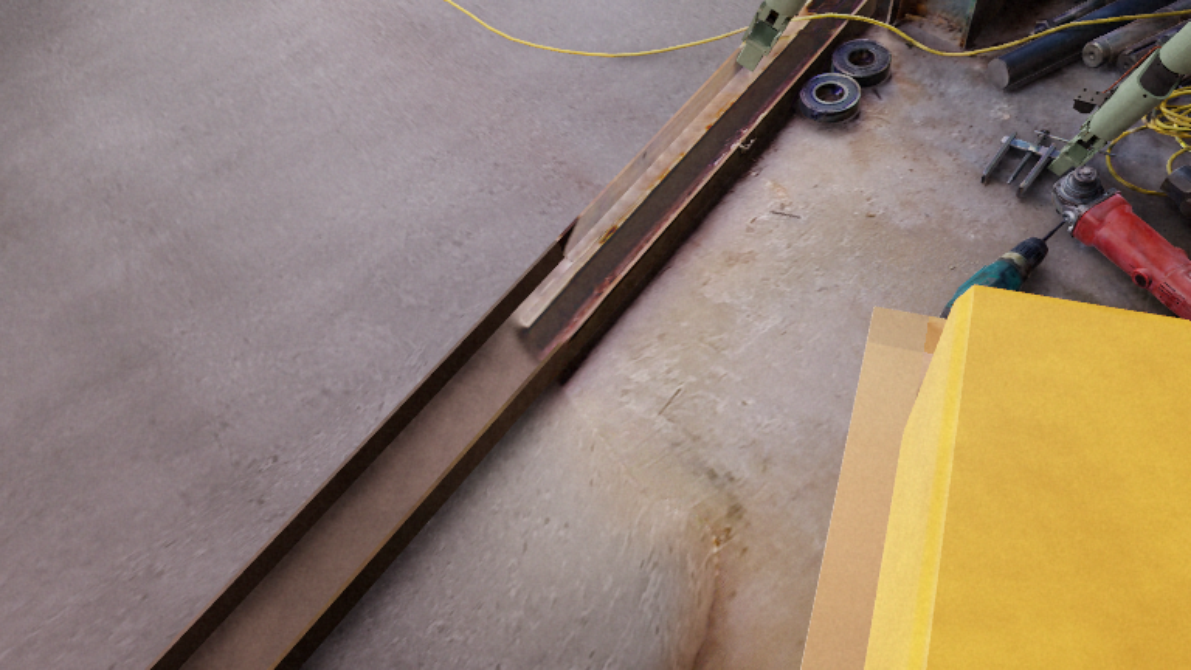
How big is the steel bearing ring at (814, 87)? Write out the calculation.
Real span ≈ 9.7 cm
Opposite edges: (800, 97), (860, 97)
Apparent span = 860 - 800 = 60 px
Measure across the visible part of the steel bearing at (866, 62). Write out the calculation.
Real span ≈ 10.2 cm
Opposite edges: (837, 47), (888, 74)
Apparent span = √((888 - 837)² + (74 - 47)²) = 58 px
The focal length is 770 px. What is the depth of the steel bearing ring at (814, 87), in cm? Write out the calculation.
Depth = focal length · real span / apparent span = 770 · 9.7 / 60 = 124.5 cm
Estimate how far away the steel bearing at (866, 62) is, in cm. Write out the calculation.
Depth = focal length · real span / apparent span = 770 · 10.2 / 58 = 135.4 cm
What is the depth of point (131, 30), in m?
1.830
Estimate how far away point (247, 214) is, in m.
1.407
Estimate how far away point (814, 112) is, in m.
1.282
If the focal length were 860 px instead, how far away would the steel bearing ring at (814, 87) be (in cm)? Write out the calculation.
Depth = focal length · real span / apparent span = 860 · 9.7 / 60 = 139.0 cm
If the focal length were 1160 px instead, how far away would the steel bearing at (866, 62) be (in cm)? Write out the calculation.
Depth = focal length · real span / apparent span = 1160 · 10.2 / 58 = 204.0 cm
